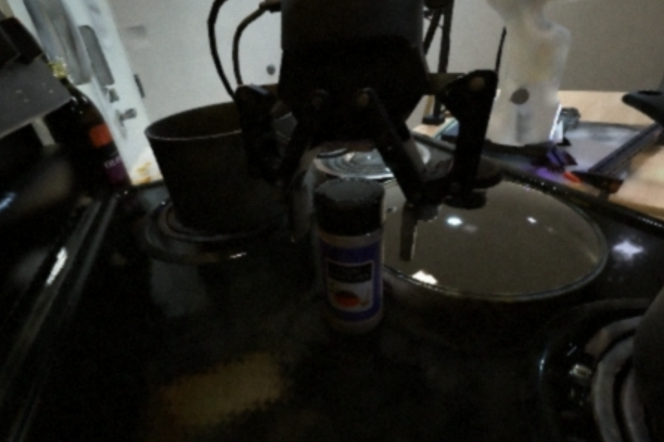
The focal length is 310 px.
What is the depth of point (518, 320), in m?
0.220
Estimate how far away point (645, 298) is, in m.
0.231
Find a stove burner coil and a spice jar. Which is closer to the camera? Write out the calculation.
Stove burner coil: pixel (594, 384), depth ≈ 17.4 cm
Spice jar: pixel (350, 273), depth ≈ 20.2 cm
Compare the depths: 17.4 < 20.2
Closer: stove burner coil
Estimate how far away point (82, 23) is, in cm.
106.3
